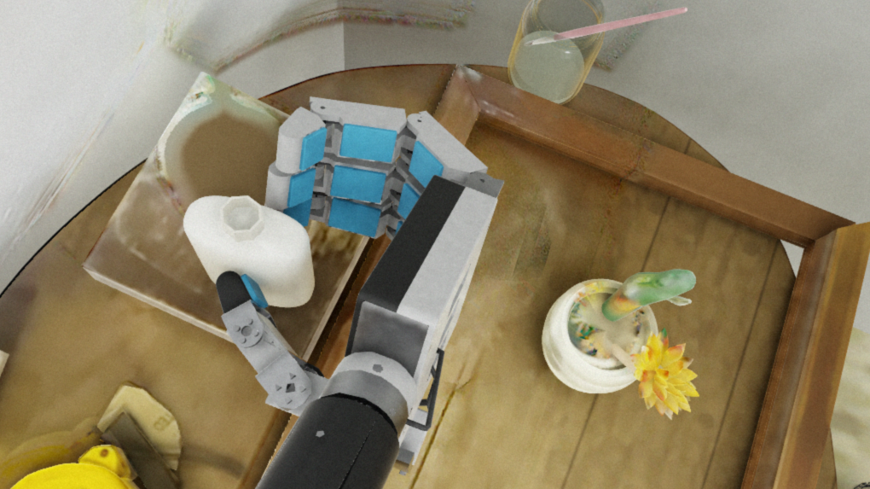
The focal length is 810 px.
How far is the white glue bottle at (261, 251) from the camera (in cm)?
48.9
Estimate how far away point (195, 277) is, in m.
0.562
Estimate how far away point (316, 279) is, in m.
0.578
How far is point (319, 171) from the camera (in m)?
0.496
